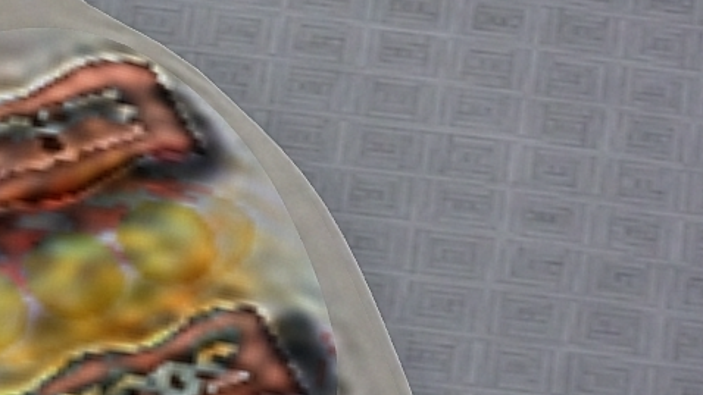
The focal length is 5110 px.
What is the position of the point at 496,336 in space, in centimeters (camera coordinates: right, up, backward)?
(1.9, -1.8, -66.0)

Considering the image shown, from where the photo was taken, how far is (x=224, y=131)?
2.069ft

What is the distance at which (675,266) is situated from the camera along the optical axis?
0.668 meters

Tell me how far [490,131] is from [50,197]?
0.083 metres

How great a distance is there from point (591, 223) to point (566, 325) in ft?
0.055

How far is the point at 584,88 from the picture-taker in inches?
26.95

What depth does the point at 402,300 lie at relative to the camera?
663 mm

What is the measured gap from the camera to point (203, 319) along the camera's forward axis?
609mm

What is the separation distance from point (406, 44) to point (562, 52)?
0.069ft

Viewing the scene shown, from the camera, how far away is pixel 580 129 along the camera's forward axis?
0.680m

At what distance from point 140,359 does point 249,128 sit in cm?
4.2

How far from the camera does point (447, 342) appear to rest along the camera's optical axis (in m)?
0.659

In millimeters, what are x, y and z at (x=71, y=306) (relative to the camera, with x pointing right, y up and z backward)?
(-33, -13, -609)

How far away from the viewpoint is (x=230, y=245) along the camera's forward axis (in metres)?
0.617
